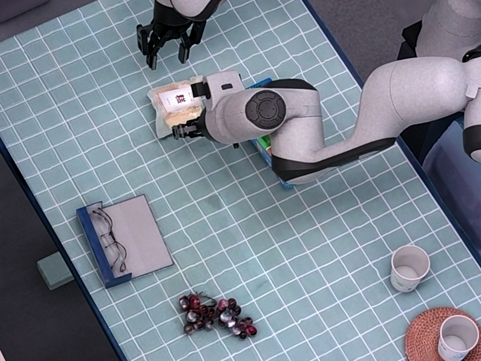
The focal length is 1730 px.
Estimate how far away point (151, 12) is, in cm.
349.4
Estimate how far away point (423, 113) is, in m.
2.85
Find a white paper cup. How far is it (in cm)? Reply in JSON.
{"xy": [410, 256], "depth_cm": 324.3}
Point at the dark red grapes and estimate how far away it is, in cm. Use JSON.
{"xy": [226, 321], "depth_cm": 315.0}
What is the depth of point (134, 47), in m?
3.45
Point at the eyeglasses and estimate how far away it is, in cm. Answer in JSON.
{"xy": [110, 226], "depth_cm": 324.3}
